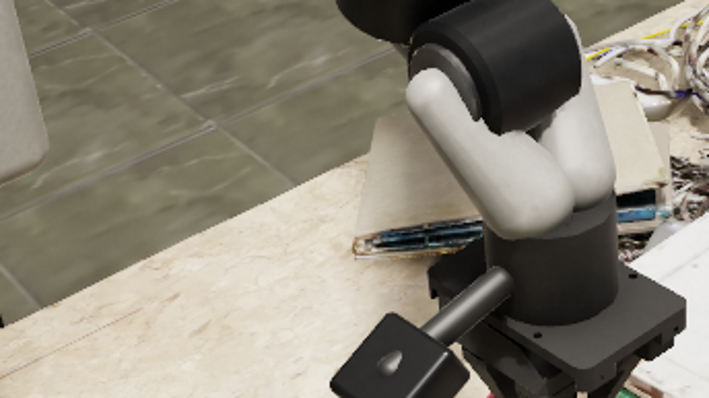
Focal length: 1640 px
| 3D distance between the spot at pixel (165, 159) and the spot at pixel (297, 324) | 155.8 cm |
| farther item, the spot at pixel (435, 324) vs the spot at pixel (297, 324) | the spot at pixel (297, 324) |
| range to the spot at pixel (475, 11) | 65.5 cm |
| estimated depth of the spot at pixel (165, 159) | 262.0 cm |
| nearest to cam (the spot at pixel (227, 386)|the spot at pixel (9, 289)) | the spot at pixel (227, 386) |
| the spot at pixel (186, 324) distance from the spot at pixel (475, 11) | 50.3 cm |
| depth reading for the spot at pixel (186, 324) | 110.4 cm |
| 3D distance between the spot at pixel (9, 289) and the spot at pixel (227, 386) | 139.1 cm |
